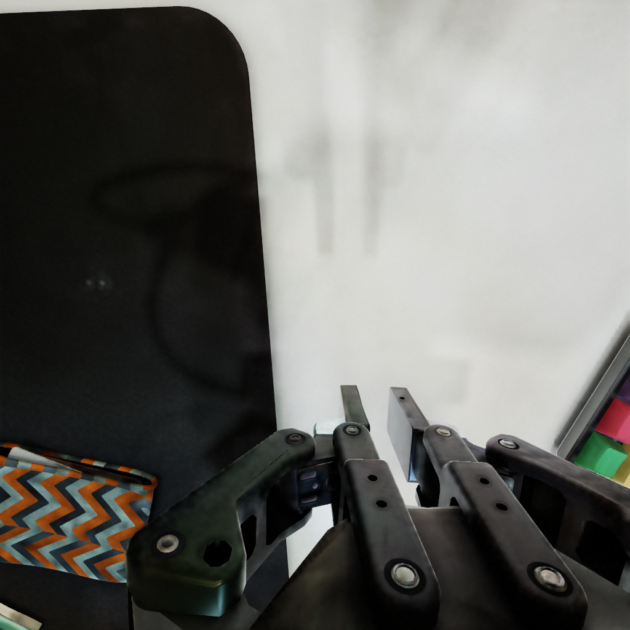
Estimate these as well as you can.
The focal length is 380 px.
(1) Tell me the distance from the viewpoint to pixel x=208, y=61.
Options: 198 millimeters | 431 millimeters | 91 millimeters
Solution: 198 millimeters
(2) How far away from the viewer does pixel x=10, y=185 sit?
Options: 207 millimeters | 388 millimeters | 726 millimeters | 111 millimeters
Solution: 207 millimeters
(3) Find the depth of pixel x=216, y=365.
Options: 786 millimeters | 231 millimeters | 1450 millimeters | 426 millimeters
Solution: 231 millimeters
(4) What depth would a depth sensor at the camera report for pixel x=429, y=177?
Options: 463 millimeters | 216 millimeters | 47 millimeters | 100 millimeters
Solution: 216 millimeters
